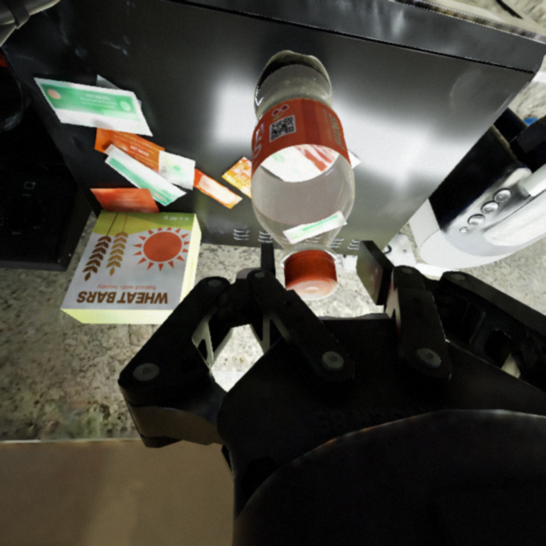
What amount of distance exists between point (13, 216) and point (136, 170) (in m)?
0.23

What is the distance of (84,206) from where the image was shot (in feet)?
1.57

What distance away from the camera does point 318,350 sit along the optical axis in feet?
0.24

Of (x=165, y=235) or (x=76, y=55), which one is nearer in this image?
(x=76, y=55)

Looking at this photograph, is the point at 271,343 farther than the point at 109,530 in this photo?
No

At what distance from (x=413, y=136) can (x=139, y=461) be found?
37.8 centimetres

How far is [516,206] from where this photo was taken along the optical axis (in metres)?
0.39

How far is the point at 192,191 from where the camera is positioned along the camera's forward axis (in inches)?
14.68

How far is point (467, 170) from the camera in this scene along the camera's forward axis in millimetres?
427

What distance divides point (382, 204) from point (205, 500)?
38.9 centimetres

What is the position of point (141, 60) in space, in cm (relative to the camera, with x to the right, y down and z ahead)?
(-11.6, -18.8, 24.2)

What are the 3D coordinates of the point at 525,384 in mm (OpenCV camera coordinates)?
(66, 29, 72)

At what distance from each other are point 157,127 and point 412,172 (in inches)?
12.19

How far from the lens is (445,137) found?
31.1 cm

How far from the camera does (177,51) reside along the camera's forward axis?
238 millimetres

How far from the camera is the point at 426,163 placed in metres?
0.34
